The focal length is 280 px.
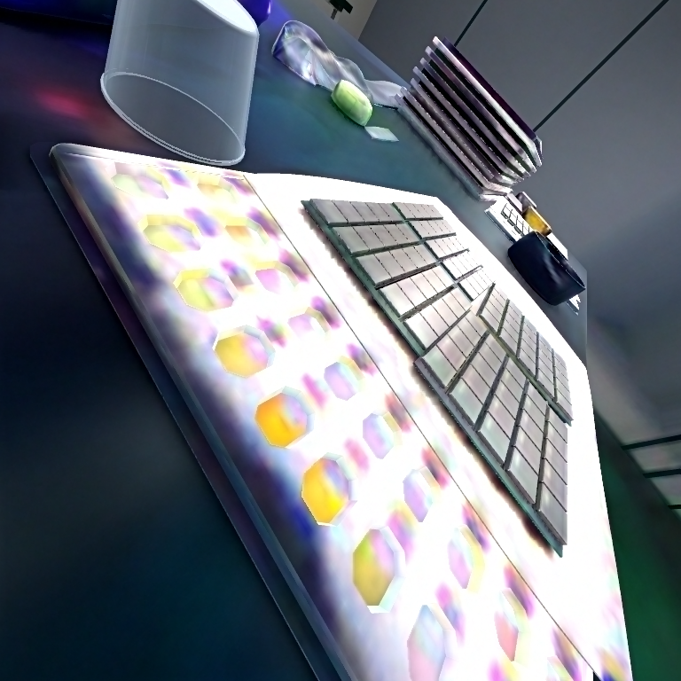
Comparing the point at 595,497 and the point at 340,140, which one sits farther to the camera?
the point at 340,140

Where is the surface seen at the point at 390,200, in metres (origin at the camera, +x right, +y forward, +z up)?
(0.051, 0.282, 0.142)

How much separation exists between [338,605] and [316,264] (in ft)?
0.47

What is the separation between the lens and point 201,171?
0.14 metres

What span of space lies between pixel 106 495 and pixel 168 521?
0.02 metres

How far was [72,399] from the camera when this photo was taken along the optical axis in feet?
0.25

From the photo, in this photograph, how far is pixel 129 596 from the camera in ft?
0.21

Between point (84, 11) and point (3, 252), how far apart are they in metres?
0.17

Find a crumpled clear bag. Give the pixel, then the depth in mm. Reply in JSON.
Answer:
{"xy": [305, 53], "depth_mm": 344}

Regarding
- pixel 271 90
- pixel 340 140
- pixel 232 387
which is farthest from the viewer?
pixel 340 140

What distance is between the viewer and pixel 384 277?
0.18m

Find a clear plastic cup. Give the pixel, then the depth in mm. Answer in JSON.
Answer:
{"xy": [206, 53], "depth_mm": 125}

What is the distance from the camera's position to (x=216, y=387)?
0.09m

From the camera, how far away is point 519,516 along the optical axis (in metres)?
0.14

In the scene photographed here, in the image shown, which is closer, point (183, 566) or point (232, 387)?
point (183, 566)

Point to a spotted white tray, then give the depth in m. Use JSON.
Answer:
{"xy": [264, 372], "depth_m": 0.105}

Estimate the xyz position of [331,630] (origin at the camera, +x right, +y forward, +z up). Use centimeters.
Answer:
(-0.3, 7.6, -8.0)

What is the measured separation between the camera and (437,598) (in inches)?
3.84

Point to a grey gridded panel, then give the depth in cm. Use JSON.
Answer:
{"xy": [492, 394], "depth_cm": 18.1}

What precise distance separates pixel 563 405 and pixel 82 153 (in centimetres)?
34.5

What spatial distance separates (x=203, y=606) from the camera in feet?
0.23
